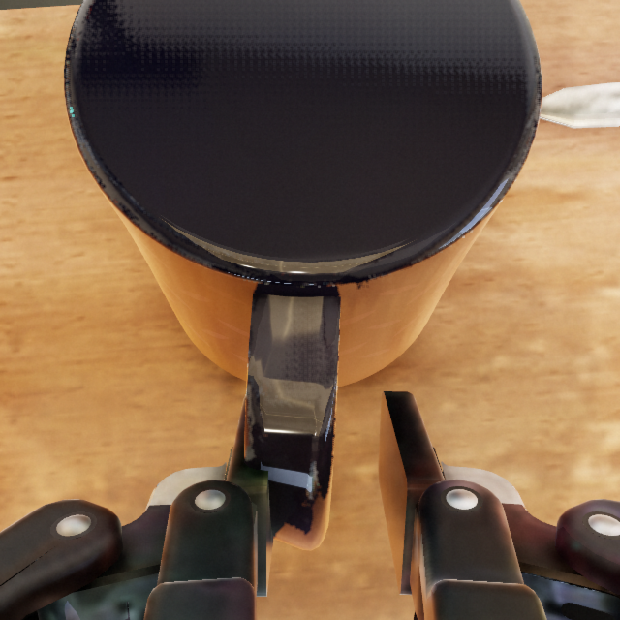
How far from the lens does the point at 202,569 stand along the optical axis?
0.270 ft

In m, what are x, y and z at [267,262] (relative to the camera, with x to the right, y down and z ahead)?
(-0.007, -0.007, 0.103)

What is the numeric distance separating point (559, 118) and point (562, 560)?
0.544ft

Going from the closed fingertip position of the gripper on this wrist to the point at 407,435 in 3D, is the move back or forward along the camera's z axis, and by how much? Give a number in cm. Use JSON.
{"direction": "back", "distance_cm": 2.3}

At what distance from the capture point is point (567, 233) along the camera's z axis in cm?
21.0

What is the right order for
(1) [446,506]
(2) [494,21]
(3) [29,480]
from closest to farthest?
(1) [446,506] → (2) [494,21] → (3) [29,480]

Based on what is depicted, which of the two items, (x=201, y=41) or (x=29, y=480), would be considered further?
(x=29, y=480)

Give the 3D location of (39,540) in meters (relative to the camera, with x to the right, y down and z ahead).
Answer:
(-0.036, 0.030, 0.088)

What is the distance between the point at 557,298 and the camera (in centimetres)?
20.5

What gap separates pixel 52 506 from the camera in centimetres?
9.5

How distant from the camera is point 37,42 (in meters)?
0.23

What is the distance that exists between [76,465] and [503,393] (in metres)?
0.13

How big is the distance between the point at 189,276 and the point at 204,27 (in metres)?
0.04

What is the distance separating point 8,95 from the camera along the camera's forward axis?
0.22 meters

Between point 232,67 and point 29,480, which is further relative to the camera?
point 29,480

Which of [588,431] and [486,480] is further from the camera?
[588,431]

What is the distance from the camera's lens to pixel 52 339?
0.661 ft

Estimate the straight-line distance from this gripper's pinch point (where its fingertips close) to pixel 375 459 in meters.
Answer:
0.05

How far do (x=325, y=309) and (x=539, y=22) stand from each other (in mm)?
174

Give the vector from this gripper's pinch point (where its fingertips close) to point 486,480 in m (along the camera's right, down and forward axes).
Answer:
(0.025, 0.002, -0.032)

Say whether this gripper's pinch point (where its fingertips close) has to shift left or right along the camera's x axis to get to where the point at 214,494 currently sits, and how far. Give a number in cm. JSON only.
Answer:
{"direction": "left", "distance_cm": 1.8}

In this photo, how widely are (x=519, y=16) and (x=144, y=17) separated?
65 millimetres

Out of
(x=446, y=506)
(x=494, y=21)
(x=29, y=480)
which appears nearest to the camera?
(x=446, y=506)

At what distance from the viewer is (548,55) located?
0.745ft

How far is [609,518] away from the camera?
0.09 m

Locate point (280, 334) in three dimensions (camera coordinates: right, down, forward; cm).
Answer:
(-0.5, 0.4, 10.9)
